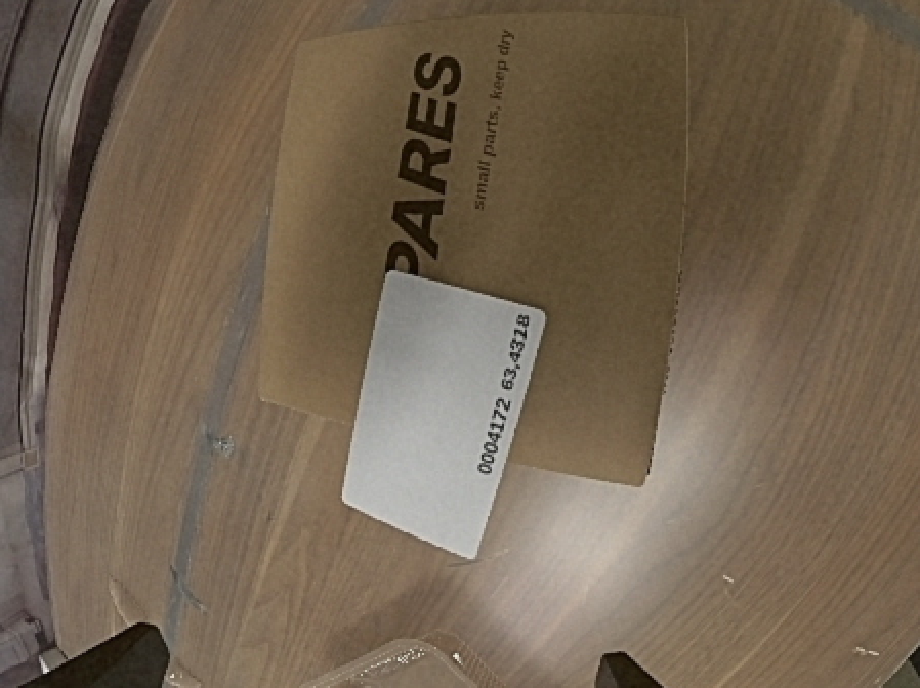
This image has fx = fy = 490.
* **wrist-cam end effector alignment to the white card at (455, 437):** Right 1.7 centimetres, up 1.4 centimetres.
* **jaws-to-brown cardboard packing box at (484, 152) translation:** Right 2.6 centimetres, up 10.4 centimetres, forward 9.4 centimetres.
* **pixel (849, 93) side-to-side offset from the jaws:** Right 21.2 centimetres.
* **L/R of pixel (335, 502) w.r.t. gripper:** Left.
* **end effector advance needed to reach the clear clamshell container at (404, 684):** 15.3 centimetres.
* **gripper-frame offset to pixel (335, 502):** Left 5.6 centimetres, down 7.7 centimetres, forward 19.0 centimetres.
